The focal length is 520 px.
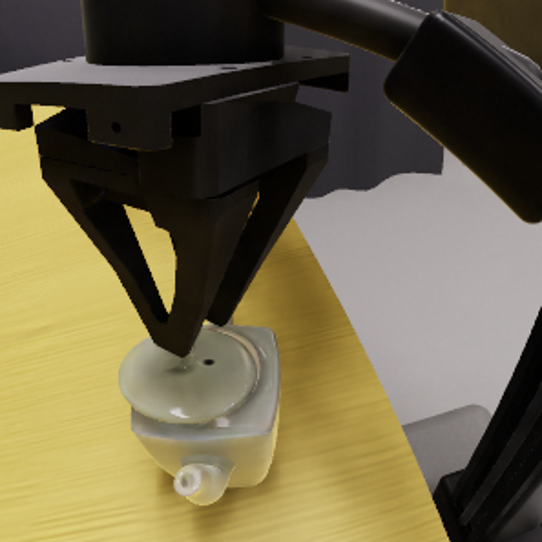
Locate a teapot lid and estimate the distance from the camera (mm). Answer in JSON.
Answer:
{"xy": [157, 371], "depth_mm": 198}

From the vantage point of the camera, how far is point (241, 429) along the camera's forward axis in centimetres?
19.6

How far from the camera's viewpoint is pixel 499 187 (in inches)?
3.74

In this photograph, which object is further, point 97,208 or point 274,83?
point 97,208

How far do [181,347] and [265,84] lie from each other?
0.09 metres

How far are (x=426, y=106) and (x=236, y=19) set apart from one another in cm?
5.1

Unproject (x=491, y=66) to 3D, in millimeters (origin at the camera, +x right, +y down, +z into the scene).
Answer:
(42, -38, 86)

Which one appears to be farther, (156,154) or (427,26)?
(156,154)

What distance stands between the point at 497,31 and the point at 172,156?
0.20 meters

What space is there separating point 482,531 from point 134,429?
1.826 feet

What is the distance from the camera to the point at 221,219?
12.4cm

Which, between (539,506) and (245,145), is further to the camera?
(539,506)

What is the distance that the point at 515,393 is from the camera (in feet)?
1.56

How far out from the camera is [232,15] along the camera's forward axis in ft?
0.38

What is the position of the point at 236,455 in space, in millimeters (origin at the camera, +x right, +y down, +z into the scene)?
(-13, 76, 206)

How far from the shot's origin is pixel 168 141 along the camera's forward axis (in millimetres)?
99

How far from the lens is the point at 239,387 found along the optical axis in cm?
19.6

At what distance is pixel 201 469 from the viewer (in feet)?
0.61
